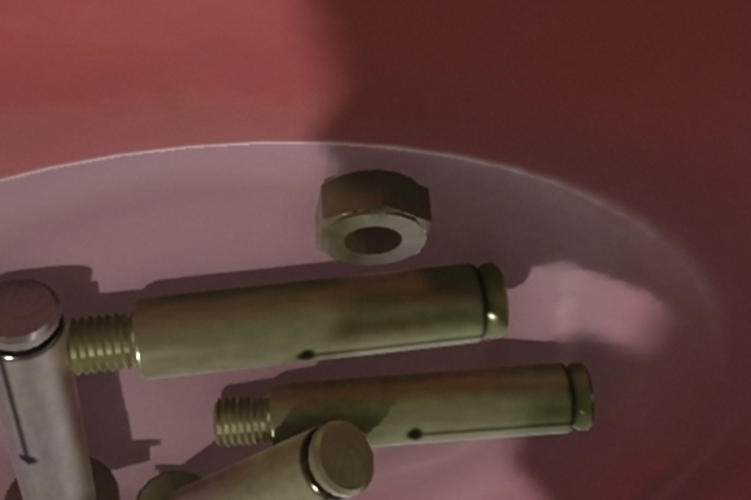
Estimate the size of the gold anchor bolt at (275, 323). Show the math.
True span: about 6.0 cm
Endpoints: (66, 347), (508, 298)
Apparent span = sqrt((508 - 66)^2 + (347 - 298)^2) = 445 px
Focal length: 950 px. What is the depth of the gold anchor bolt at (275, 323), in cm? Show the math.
Depth = focal length * true span / apparent span = 950 * 6.0 / 445 = 12.8 cm
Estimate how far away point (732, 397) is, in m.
0.137
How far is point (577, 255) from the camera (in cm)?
13.1
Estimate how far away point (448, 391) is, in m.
0.149
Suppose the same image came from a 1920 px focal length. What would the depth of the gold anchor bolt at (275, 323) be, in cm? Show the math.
Depth = focal length * true span / apparent span = 1920 * 6.0 / 445 = 25.9 cm
